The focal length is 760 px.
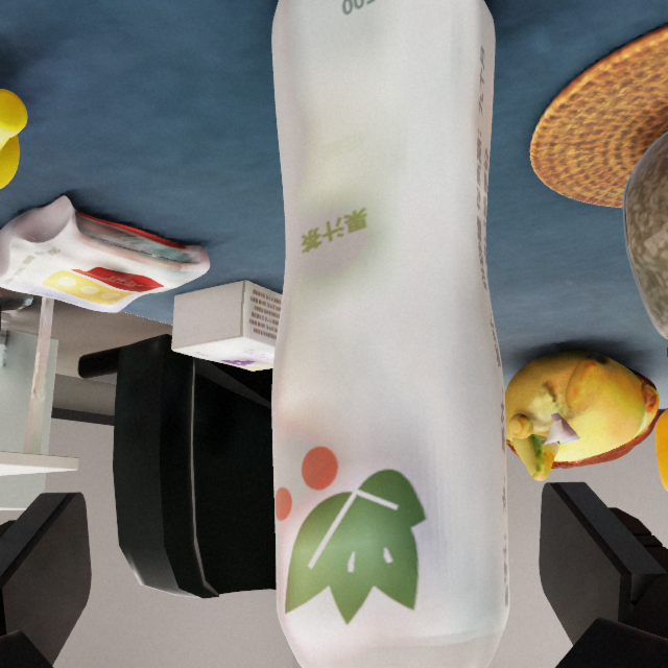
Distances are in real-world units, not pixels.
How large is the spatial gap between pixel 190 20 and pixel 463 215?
11.2 centimetres

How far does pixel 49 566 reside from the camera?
0.401ft

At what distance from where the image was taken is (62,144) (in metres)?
0.316

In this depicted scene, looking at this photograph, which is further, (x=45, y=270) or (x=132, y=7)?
(x=45, y=270)

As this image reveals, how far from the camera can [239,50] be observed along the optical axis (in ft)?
0.832

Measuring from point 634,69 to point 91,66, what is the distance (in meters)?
0.185

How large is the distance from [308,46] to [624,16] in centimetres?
10.4

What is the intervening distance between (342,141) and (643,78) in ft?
0.419

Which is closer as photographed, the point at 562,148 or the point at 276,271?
the point at 562,148

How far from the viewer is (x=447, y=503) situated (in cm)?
16.9

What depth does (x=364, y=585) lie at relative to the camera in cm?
16.5

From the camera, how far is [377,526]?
0.548 ft

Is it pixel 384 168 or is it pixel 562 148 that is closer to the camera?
pixel 384 168

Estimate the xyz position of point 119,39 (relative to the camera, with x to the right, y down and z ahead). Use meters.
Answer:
(-0.070, -0.096, 0.248)

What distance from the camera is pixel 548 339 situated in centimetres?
64.0

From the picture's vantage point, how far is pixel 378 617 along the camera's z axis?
163 mm

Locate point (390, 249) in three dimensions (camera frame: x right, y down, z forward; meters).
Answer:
(0.014, -0.020, 0.184)
